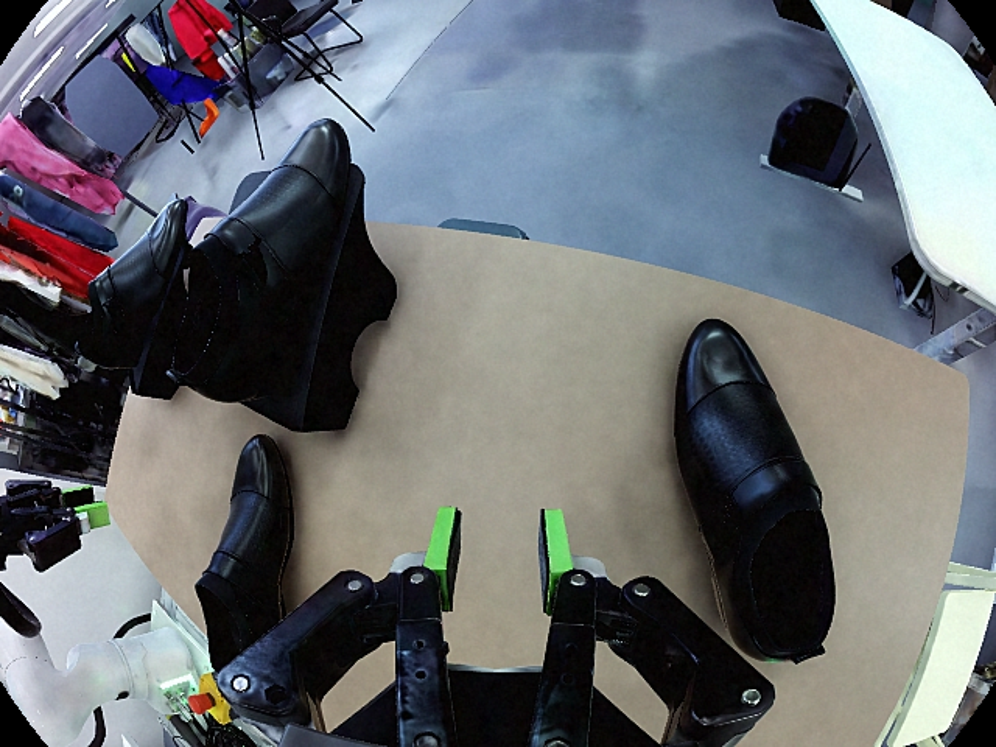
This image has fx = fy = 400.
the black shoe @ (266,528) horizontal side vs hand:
Left.
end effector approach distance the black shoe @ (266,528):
13.8 cm.
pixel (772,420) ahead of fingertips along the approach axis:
9.0 cm.
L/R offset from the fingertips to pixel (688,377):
Right: 14.4 cm.
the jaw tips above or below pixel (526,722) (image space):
Above.
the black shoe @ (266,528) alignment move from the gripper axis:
Left: 22.7 cm; down: 12.9 cm.
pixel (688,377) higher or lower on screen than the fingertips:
Higher.
